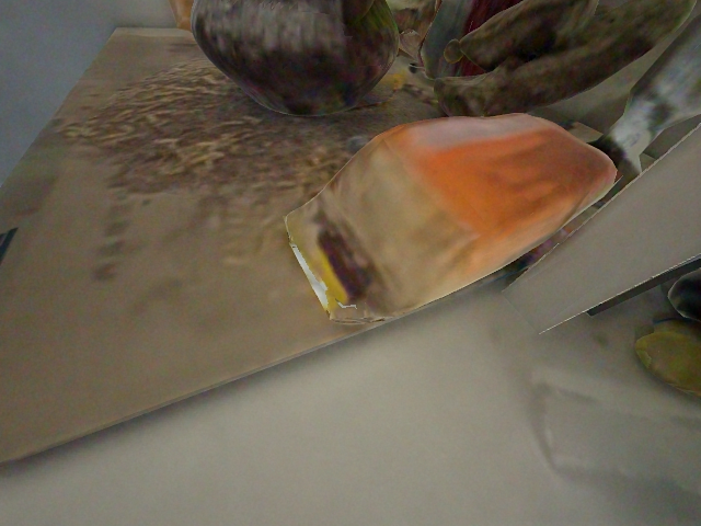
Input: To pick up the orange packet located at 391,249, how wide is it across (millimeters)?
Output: About 46 mm
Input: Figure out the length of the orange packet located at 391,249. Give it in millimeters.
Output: About 96 mm
